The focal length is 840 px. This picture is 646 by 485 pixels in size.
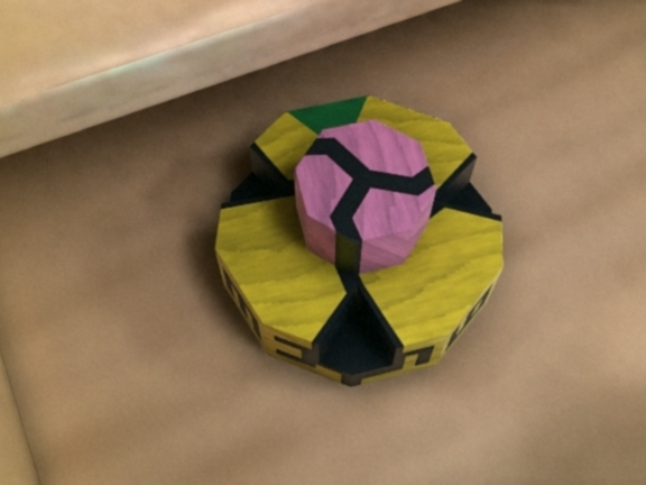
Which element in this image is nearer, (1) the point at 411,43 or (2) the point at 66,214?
(2) the point at 66,214

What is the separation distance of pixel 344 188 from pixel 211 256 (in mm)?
47

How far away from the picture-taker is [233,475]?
0.174 m

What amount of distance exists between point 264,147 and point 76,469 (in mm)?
78

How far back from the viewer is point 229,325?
18.9 centimetres

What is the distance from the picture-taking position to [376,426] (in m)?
0.179

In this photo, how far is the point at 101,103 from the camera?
12.3 cm

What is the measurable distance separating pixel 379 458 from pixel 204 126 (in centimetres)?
9.2

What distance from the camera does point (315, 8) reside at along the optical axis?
0.124 metres

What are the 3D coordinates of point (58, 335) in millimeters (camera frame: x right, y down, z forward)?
(-58, 20, 188)

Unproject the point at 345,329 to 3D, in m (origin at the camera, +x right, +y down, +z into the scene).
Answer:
(0.005, 0.018, 0.179)

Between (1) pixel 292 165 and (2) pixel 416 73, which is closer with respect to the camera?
(1) pixel 292 165

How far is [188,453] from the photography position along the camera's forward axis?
0.579ft

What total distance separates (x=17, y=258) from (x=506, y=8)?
142 mm

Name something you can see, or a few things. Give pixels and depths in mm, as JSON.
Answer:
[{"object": "yellow wheel", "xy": [329, 256], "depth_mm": 171}]

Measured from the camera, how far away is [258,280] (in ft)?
0.564

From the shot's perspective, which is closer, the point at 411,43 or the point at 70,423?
the point at 70,423

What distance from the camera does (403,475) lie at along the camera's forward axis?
17.4cm
